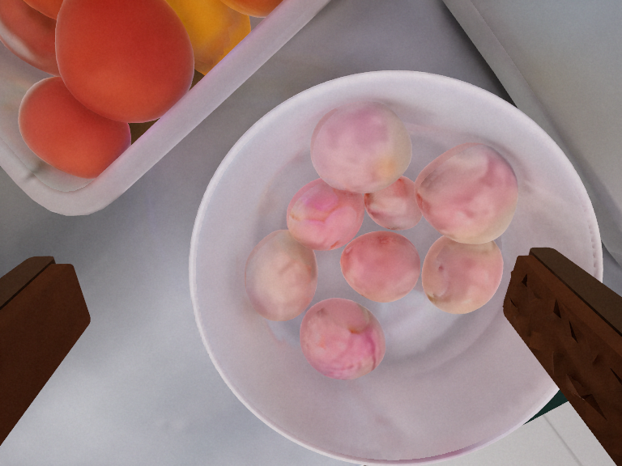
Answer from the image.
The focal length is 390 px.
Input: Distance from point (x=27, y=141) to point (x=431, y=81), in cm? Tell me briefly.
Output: My estimate is 18.1 cm.
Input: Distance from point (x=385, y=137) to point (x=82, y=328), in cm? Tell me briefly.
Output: My estimate is 15.2 cm.
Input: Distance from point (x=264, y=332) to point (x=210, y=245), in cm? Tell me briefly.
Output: My estimate is 7.3 cm.
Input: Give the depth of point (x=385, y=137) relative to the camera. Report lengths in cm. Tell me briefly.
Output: The camera is 18.3 cm from point (x=385, y=137).
